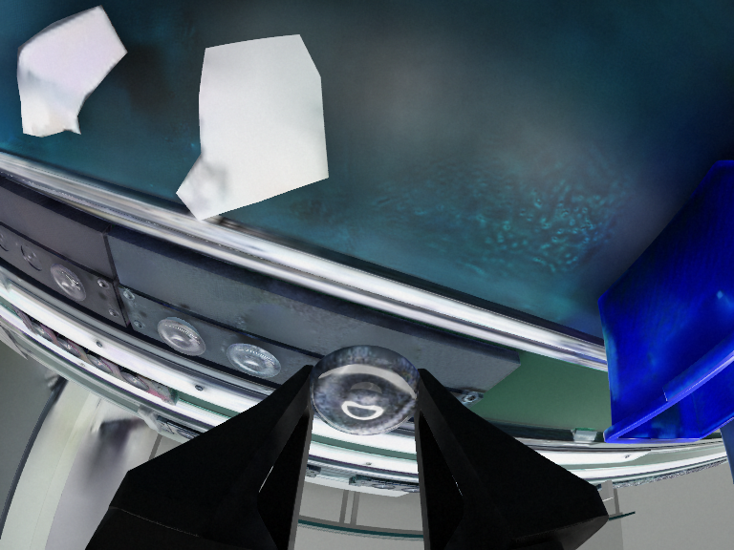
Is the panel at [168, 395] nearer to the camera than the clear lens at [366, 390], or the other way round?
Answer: The clear lens
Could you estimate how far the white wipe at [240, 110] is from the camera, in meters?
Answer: About 0.117 m
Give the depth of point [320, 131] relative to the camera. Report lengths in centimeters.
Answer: About 12.2 cm
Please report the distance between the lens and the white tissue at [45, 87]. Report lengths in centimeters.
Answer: About 10.0 cm
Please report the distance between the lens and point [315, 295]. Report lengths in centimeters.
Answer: About 18.0 cm
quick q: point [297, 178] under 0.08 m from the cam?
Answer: Nope
